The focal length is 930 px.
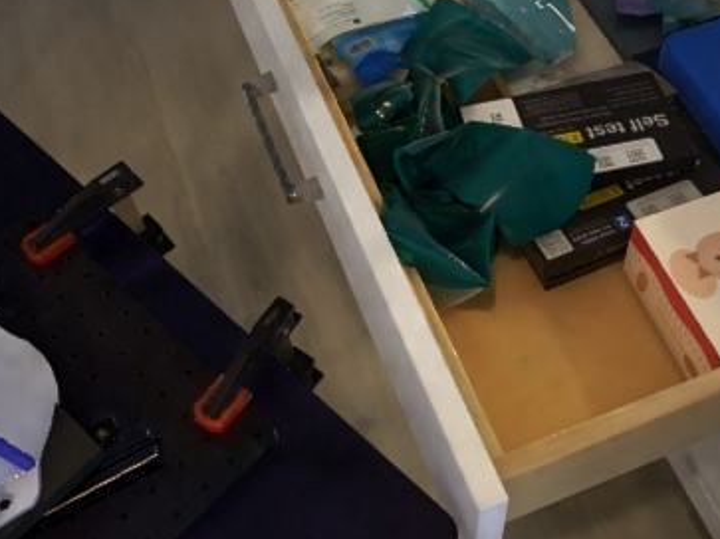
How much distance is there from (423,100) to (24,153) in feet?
1.198

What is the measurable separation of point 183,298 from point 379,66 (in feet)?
0.930

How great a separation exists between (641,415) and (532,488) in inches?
3.53

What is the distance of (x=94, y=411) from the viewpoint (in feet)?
2.307

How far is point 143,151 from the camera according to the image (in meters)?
1.823

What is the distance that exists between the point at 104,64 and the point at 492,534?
1.601 m

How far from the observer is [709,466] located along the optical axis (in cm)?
120.1

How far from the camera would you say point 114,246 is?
79.4 centimetres

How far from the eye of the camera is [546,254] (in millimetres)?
732

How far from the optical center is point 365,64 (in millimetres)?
863

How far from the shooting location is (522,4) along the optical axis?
86.2 cm

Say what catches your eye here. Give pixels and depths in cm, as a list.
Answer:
- white drawer (522,419): 70.5 cm
- dark green plastic packet (451,230): 73.5 cm

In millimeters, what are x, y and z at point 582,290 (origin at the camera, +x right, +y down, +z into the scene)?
(182, 17, 758)

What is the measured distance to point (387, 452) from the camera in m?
1.464

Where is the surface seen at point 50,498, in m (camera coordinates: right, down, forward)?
(-0.204, 0.151, 0.633)

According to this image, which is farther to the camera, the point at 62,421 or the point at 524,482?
the point at 62,421

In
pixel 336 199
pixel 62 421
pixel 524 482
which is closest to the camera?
pixel 524 482
